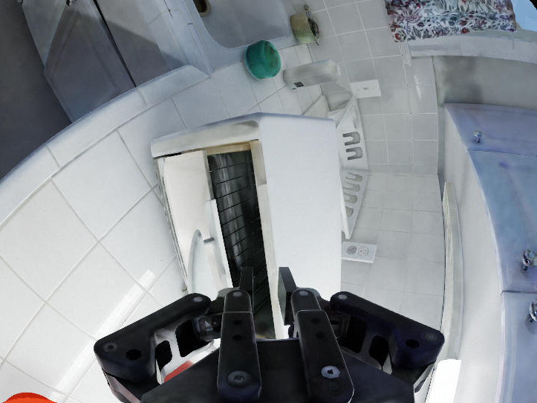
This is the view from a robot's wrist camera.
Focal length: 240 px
Operator: Move the jaws to point at the spot at 202,255: how far each way?
Robot: 48 mm left, 7 mm up.
Operator: Move the jaws to point at the spot at 215,126: how far each way?
Robot: 45 mm left, 117 mm up.
Operator: Move the jaws to point at the spot at 183,51: how far each way?
Robot: 131 mm left, 297 mm up.
